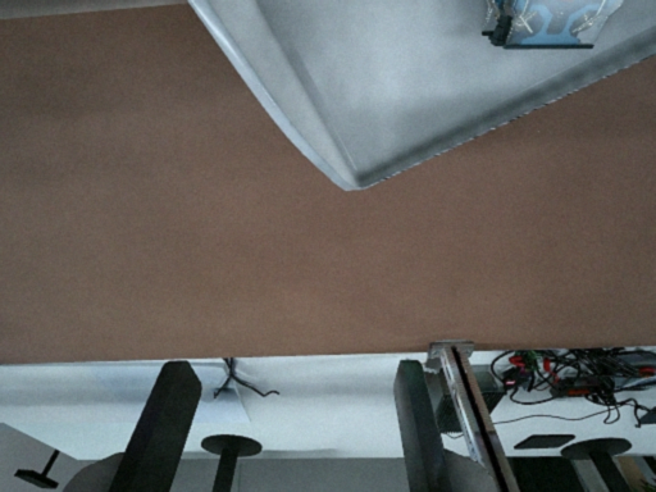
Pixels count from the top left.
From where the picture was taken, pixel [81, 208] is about 37.7cm away.
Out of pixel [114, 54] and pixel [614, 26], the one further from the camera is pixel [114, 54].
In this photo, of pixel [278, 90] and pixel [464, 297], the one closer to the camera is pixel [278, 90].
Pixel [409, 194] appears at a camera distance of 35.9cm.
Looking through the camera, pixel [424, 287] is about 46.6cm away.
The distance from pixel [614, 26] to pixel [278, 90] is 15.0cm.
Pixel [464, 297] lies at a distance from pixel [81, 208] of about 56.5cm.
